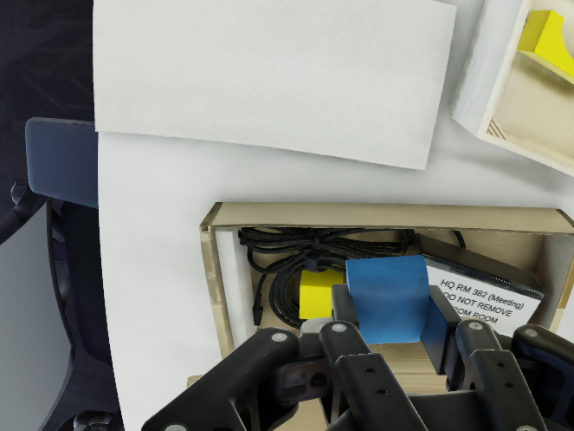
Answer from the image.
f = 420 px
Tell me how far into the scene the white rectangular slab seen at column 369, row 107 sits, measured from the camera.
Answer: Approximately 24.7 centimeters.
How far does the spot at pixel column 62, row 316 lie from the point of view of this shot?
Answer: I'd say 75.2 centimeters.
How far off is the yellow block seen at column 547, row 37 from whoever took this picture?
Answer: Roughly 19.3 centimeters from the viewpoint.
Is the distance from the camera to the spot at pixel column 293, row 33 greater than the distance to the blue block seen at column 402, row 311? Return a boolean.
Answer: true
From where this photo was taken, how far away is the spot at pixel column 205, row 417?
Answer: The depth is 8.0 centimeters.
